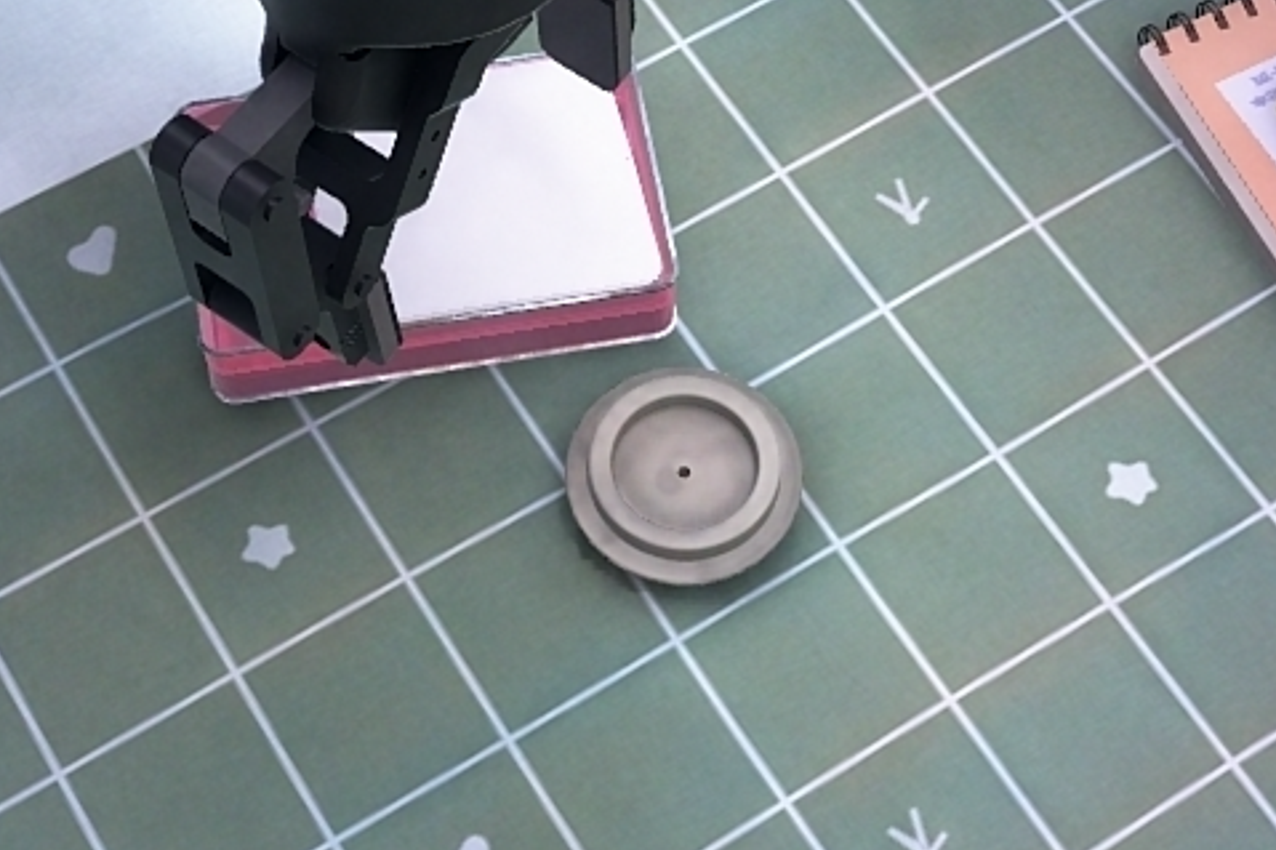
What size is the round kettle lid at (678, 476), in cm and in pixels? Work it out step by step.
Real size ≈ 6.0 cm
Opposite edges: (564, 476), (801, 476)
Apparent size = 801 − 564 = 237 px
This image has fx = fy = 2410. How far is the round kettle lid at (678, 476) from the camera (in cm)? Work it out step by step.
Depth = focal length × real size ÷ apparent size = 2410 × 6.0 ÷ 237 = 61.0 cm
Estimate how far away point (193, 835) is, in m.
0.579
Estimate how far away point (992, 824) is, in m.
0.582
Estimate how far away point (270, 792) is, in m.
0.584
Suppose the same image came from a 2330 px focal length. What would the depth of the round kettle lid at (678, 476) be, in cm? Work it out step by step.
Depth = focal length × real size ÷ apparent size = 2330 × 6.0 ÷ 237 = 59.0 cm
